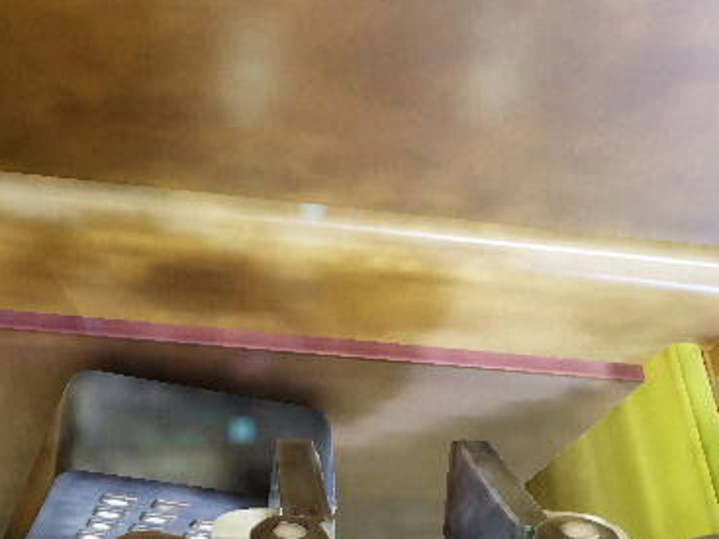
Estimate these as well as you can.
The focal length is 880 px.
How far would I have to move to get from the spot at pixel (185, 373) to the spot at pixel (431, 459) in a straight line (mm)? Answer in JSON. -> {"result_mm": 74}
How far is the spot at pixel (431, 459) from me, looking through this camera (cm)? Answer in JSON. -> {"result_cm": 22}
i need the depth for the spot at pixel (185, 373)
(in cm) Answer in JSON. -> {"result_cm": 18}
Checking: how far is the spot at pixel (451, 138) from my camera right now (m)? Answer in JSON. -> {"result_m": 0.14}
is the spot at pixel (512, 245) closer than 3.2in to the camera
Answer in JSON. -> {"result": false}
